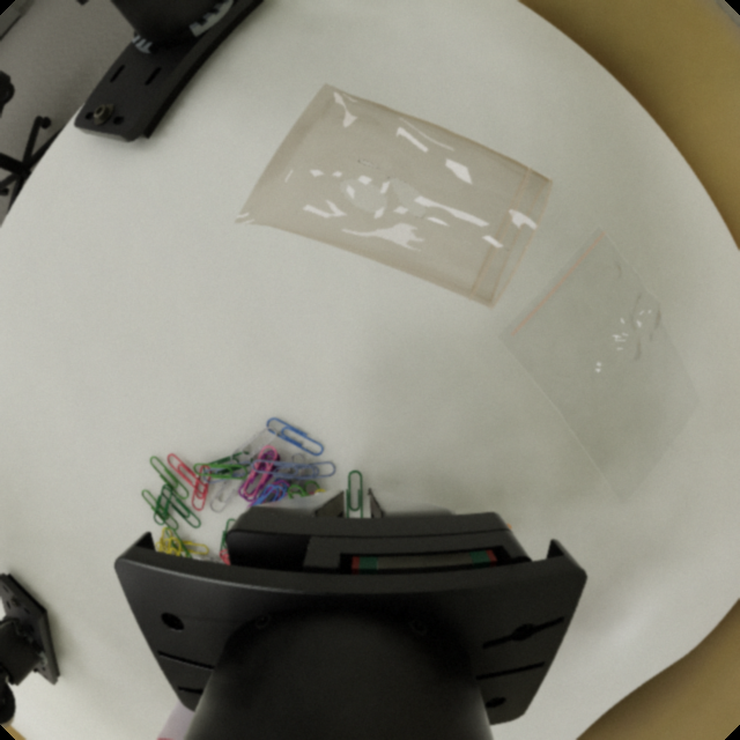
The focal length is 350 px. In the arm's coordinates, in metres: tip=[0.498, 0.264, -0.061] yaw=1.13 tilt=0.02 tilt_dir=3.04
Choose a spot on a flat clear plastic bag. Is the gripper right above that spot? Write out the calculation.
Flat clear plastic bag: pixel (641, 375)
Where the gripper would land: (359, 486)
Gap right in the picture ≈ 0.166 m
Gap up in the picture ≈ 0.056 m
Picture right, in the arm's axes = (cos(yaw), sin(yaw)) = (cos(1.13), sin(1.13)) = (0.427, 0.904)
Picture up, in the arm's axes = (-sin(yaw), cos(yaw)) = (-0.904, 0.427)
Move = gap right * picture right + gap up * picture up = 0.166 * (0.427, 0.904) + 0.056 * (-0.904, 0.427) = (0.020, 0.174) m
New position = tip + move = (0.498, 0.264) + (0.020, 0.174) = (0.518, 0.438) m
Length of the move = sqrt(0.020^2 + 0.174^2) = 0.175 m
Lined up (within 0.02 m)? 0.175 >= 0.02, so no
